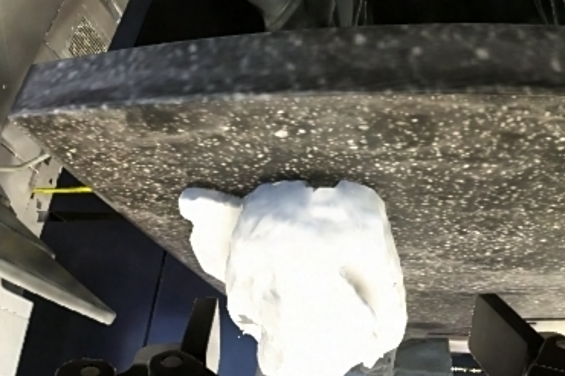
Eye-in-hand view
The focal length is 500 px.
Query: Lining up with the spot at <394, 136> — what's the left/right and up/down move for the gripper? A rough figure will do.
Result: Go 2 cm to the right and 6 cm up.
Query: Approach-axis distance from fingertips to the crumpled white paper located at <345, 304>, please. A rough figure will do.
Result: 4 cm.
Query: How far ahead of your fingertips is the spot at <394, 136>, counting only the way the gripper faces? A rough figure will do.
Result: 3 cm from the fingertips.
